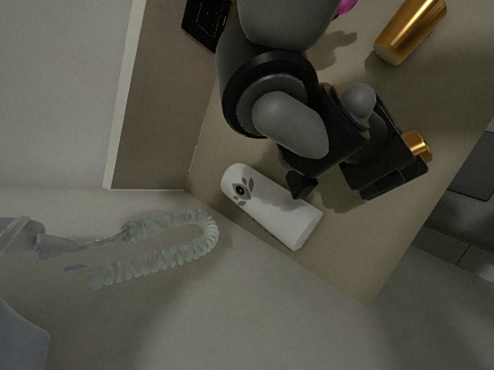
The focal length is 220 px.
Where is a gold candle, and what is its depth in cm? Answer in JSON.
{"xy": [425, 3], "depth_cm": 25.9}
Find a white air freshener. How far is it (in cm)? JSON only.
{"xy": [291, 223], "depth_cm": 35.1}
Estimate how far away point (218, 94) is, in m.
0.501
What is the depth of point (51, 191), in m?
0.350
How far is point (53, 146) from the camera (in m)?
0.347
